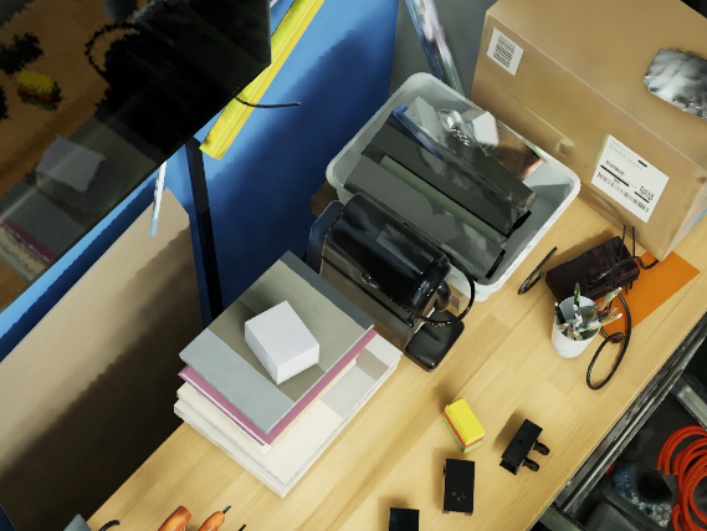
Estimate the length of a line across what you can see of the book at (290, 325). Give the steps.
Actual span ≈ 23.8 cm
Endpoints: (221, 395), (331, 285)
Span in pixels = √((331 − 221)² + (395 − 285)²) = 156 px
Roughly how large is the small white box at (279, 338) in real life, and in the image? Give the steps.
Actual span ≈ 10.4 cm
Endpoints: (261, 313), (302, 370)
Span in pixels = √((302 − 261)² + (370 − 313)²) = 70 px
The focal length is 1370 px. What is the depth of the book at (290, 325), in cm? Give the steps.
Depth = focal length × actual span / span in pixels = 1370 × 23.8 / 156 = 209.0 cm
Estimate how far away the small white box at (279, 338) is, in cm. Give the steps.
Depth = focal length × actual span / span in pixels = 1370 × 10.4 / 70 = 203.5 cm
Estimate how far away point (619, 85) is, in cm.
207.5
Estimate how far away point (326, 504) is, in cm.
207.4
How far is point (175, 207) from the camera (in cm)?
227.8
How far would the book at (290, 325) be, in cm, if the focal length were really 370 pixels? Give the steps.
Depth = focal length × actual span / span in pixels = 370 × 23.8 / 156 = 56.4 cm
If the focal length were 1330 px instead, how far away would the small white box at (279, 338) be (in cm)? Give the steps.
Depth = focal length × actual span / span in pixels = 1330 × 10.4 / 70 = 197.6 cm
